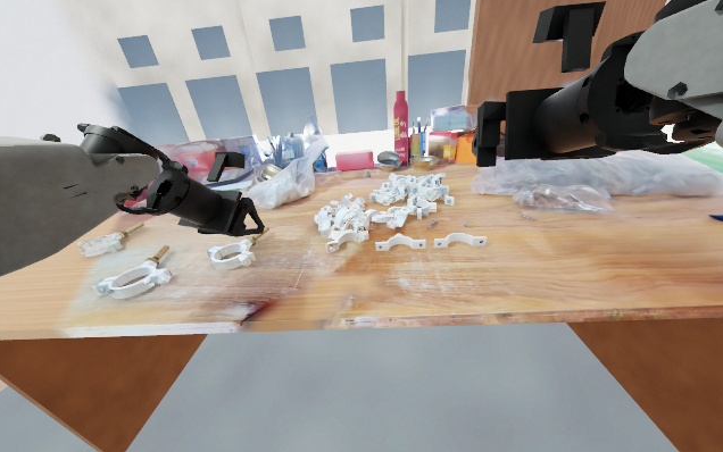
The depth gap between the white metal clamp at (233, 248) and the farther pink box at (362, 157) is 17.1 in.
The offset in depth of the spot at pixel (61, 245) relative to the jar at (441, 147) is -25.4 in.
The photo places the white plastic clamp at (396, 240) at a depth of 16.6 in.
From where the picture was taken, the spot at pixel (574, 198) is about 19.1 in away.
